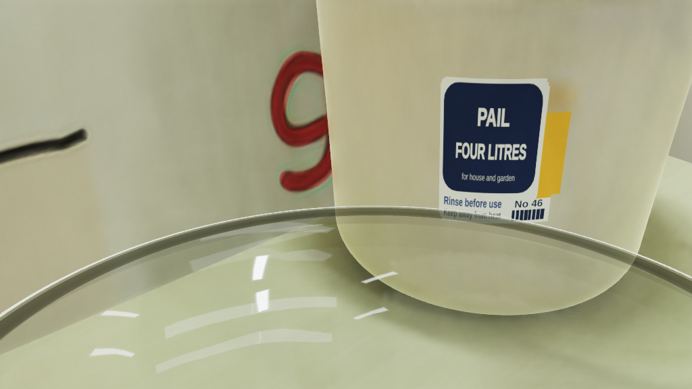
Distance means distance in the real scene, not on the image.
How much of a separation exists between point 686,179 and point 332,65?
0.29 meters

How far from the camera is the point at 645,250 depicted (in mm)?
468

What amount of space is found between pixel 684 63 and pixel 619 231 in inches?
3.27

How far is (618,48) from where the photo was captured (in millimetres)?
324

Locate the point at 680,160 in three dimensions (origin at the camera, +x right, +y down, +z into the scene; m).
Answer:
(0.239, -0.024, 0.580)

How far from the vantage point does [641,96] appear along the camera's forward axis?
0.34 m

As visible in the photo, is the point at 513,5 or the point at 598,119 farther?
the point at 598,119

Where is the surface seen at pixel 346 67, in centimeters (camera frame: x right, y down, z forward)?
(0.0, -5.8, 37.2)

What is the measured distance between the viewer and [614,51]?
32.4 centimetres

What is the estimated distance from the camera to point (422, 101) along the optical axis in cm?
34.6

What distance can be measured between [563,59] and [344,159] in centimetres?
12.5

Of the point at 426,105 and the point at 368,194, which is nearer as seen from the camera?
the point at 426,105

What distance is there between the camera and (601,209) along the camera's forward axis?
14.51 inches

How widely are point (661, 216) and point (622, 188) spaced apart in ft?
0.51

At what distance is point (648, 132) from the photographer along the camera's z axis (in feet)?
1.18

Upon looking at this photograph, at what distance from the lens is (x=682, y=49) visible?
0.34 m

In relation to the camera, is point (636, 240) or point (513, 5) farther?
point (636, 240)

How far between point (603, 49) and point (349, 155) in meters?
0.13

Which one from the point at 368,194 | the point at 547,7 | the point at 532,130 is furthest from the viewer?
the point at 368,194

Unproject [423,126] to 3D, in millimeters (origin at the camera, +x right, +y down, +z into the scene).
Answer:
(34, -29, 352)

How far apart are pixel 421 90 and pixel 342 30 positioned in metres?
0.05

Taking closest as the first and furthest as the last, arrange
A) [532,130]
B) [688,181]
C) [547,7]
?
[547,7] < [532,130] < [688,181]

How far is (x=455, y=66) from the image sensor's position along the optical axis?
1.087 feet
